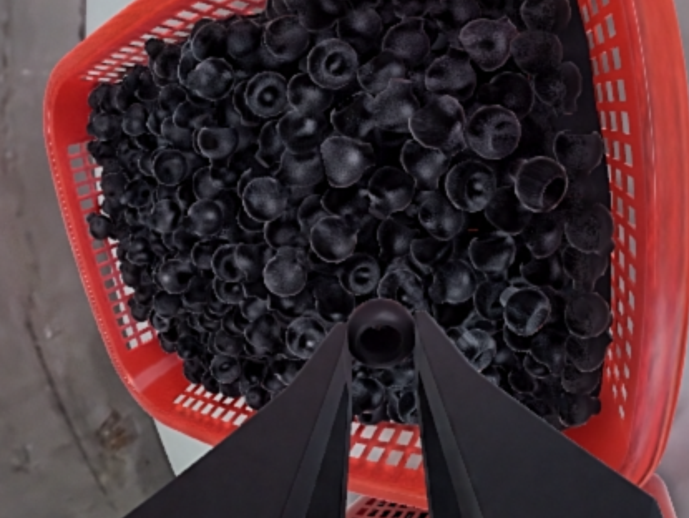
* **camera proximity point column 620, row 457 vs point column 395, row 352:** point column 395, row 352
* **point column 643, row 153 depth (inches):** 3.7
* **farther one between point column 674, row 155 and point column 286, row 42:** point column 286, row 42
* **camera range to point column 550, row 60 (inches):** 4.8
